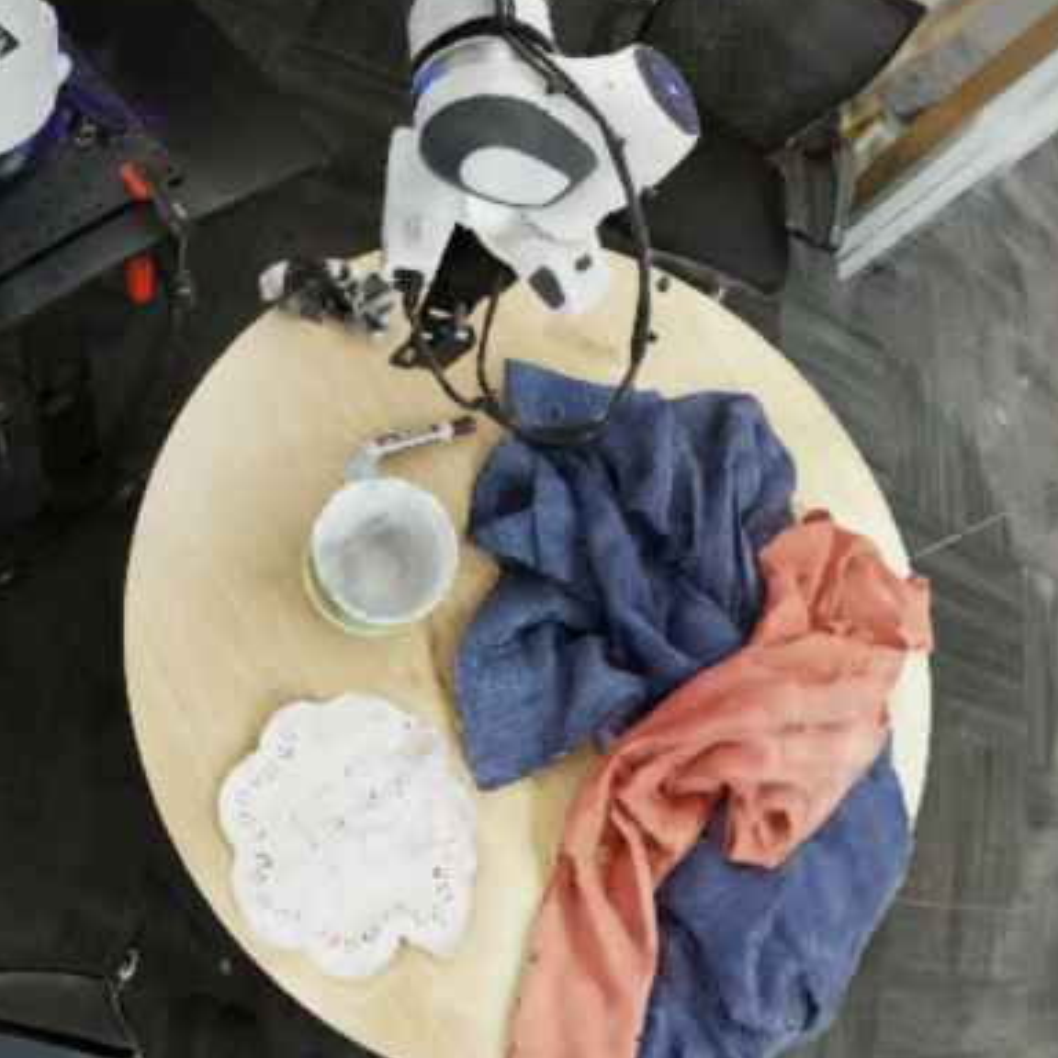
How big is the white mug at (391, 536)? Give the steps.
True size ~ 13.2 cm
Opposite edges: (344, 630), (417, 485)
Size in pixels = sqrt((417 - 344)**2 + (630 - 485)**2) = 162 px
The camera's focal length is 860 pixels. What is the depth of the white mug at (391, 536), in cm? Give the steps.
Depth = focal length * true size / size in pixels = 860 * 13.2 / 162 = 70.1 cm
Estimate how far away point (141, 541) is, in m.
0.664
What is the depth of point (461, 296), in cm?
64.3
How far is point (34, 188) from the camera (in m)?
0.607
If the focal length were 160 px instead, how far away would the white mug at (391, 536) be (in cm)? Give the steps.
Depth = focal length * true size / size in pixels = 160 * 13.2 / 162 = 13.0 cm
